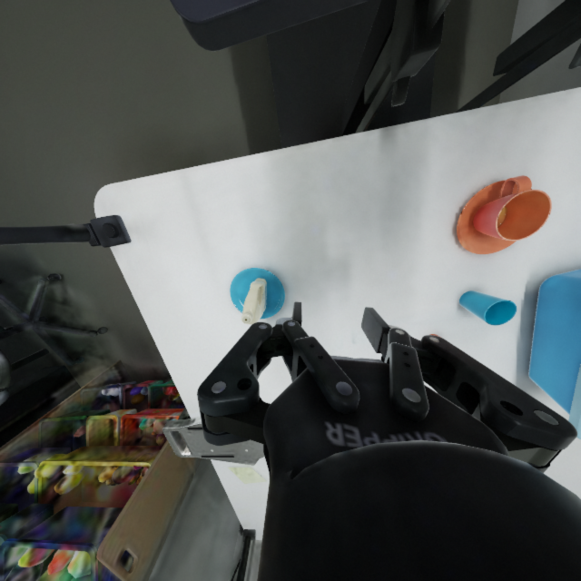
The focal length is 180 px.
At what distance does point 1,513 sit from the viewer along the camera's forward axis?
67.6cm

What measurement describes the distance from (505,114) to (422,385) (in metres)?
0.37

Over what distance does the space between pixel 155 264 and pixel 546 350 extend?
69.0 cm

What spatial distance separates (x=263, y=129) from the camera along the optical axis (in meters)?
0.84

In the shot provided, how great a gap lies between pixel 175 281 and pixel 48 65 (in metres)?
1.44

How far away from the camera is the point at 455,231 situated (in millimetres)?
272

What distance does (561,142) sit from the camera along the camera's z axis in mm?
228

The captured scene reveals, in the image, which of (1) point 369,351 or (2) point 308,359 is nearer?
(2) point 308,359

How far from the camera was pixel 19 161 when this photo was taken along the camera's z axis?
971 millimetres

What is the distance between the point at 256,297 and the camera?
0.26m

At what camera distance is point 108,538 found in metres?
0.54

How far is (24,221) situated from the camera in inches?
42.74

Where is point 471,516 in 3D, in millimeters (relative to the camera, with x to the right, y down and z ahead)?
(26, 33, 26)

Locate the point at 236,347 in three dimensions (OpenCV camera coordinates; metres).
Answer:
(-0.028, 0.030, 0.094)

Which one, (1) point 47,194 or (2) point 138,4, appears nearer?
(2) point 138,4

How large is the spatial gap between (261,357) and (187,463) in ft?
3.89

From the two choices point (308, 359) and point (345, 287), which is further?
point (345, 287)
